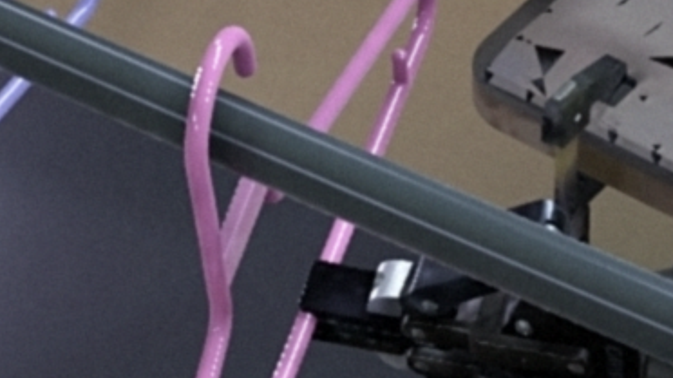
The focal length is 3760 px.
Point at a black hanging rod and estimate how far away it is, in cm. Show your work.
Pixel: (646, 311)
Endpoints: (568, 320), (598, 249)
Apparent size = sqrt((598 - 568)^2 + (320 - 249)^2) = 77 px
Physical size ≈ 2.2 cm
Depth = focal length * physical size / apparent size = 3760 * 2.2 / 77 = 107.4 cm
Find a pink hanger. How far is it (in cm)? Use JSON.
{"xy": [241, 217], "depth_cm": 119.9}
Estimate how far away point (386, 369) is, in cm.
210.7
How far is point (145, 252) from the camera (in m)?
2.183
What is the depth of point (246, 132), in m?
1.151
